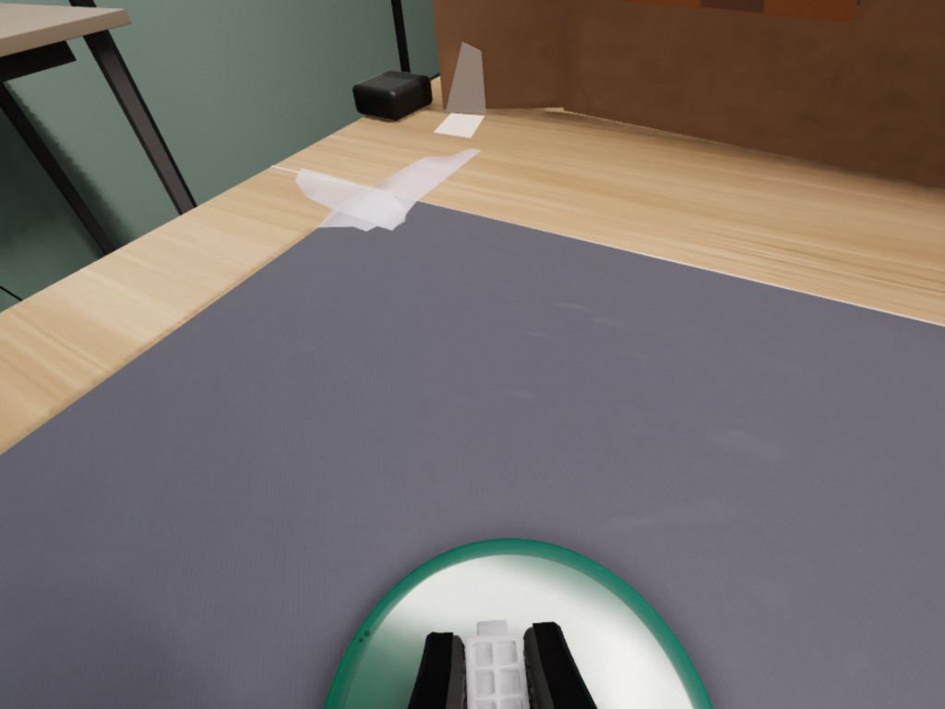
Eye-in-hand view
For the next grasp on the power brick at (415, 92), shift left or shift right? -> Left.
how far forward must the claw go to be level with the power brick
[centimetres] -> About 36.9 cm.
